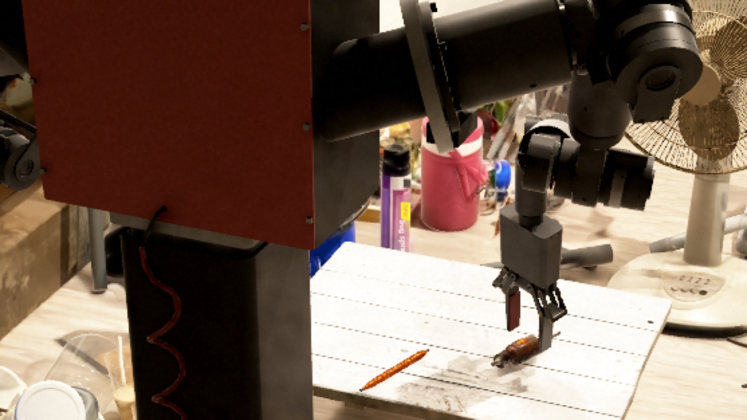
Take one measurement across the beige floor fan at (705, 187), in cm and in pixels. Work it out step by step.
Real span: about 63.4 cm
Opposite edges: (679, 336), (738, 10)
Span in the image = sqrt((738 - 679)^2 + (336 - 10)^2) = 331 px
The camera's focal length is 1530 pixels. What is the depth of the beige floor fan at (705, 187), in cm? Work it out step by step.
Depth = focal length * real span / span in the image = 1530 * 63.4 / 331 = 293.1 cm
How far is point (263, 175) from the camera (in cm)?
149.9
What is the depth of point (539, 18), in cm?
144.1
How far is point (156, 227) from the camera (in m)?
1.579
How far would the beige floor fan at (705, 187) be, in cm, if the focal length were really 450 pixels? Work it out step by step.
Depth = focal length * real span / span in the image = 450 * 63.4 / 331 = 86.2 cm
